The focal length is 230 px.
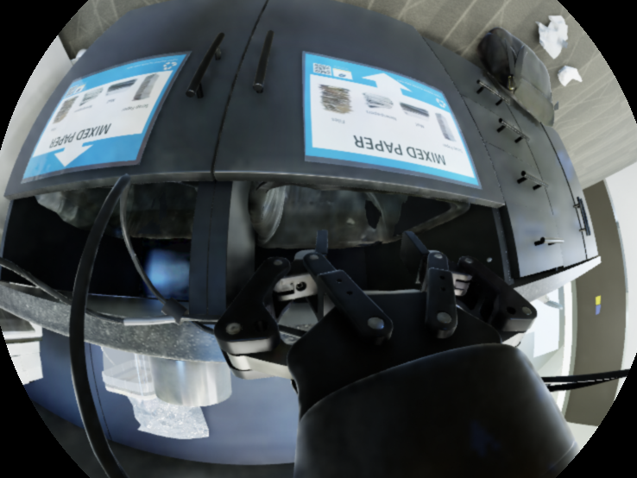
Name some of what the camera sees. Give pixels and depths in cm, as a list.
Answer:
- bag [523,76]: 41.4 cm
- cabinet door [574,191]: 53.0 cm
- drawer [534,238]: 32.6 cm

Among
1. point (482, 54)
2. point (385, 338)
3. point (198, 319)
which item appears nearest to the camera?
point (385, 338)

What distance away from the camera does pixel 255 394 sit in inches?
26.47

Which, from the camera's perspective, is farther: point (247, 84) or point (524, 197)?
point (524, 197)

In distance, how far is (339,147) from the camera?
0.252m

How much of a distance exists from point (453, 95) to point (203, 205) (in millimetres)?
521

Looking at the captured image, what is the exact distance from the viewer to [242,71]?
25.7cm

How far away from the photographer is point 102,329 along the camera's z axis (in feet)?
0.447

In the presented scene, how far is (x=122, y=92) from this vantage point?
20.3cm

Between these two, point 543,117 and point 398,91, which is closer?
point 398,91

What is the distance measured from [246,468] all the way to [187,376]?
87.6 cm

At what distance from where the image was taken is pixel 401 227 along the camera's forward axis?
1.828 ft

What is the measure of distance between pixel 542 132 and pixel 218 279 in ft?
3.953

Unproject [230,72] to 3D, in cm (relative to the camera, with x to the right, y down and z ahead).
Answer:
(-12.6, -23.6, 25.2)

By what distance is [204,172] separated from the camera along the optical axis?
212 millimetres

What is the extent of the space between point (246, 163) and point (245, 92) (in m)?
0.116

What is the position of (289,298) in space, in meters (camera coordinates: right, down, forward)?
(-0.016, 0.032, 0.120)

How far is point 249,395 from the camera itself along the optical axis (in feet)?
2.189
